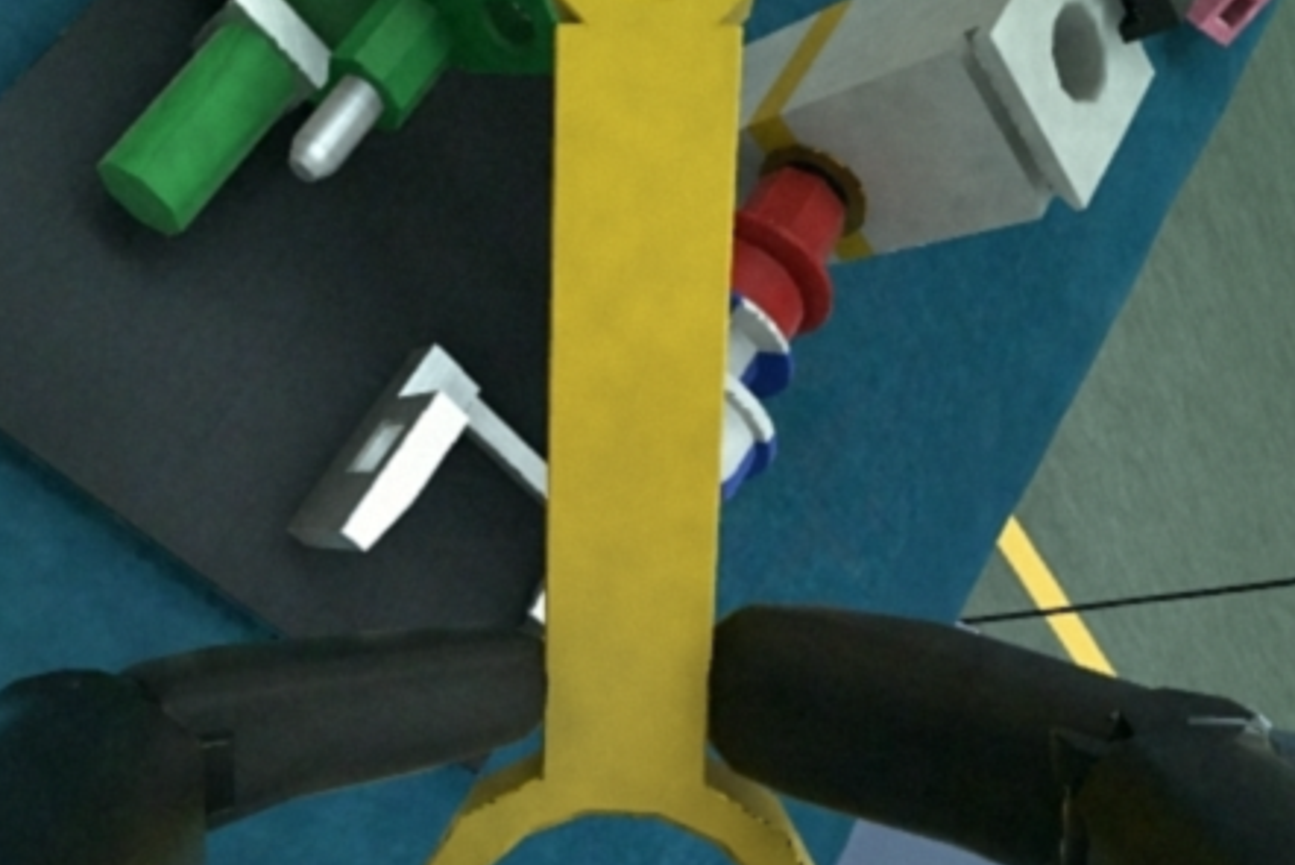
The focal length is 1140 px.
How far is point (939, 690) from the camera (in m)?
0.092
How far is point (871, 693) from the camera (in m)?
0.095
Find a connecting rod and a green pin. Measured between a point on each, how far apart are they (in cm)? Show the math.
Connecting rod: at (616, 558), depth: about 10.6 cm
Green pin: at (200, 107), depth: about 19.9 cm
Difference across the image: about 10.8 cm
Depth difference = 19.9 - 10.6 = 9.3 cm
Total distance = sqrt(difference across the image^2 + depth difference^2) = sqrt(10.8^2 + 9.3^2) = 14.3 cm
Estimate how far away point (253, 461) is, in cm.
23.2
